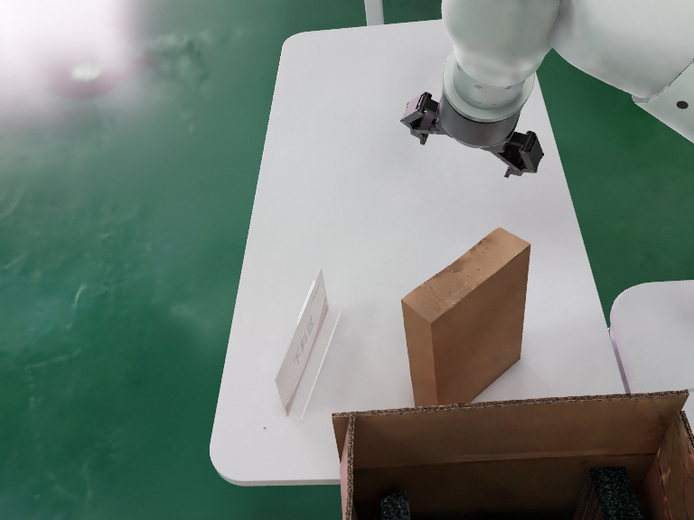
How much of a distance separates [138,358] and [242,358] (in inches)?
40.94

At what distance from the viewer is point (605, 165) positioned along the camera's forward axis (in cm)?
231.6

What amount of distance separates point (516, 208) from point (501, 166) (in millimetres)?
118

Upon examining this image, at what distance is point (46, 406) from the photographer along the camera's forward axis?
191.9 cm

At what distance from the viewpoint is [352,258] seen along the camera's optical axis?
3.886 ft

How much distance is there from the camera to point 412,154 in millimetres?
1355

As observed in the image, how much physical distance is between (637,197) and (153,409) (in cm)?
164.3

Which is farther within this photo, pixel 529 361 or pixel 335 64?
pixel 335 64

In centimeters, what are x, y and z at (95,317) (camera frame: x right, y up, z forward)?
(-79.3, -18.1, 212.4)

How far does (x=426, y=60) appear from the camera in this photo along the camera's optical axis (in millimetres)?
1582

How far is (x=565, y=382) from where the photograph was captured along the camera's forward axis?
3.192ft

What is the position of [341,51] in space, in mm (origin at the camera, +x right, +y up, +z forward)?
(-14, 510, 1650)

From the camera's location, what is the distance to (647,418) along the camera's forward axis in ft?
2.46

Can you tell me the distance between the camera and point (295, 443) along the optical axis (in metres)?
0.96

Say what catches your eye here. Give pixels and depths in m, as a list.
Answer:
- small cardboard box (444, 320): 0.791 m

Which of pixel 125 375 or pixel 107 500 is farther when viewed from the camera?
pixel 125 375

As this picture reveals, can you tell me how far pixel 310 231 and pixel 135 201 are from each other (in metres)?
1.44
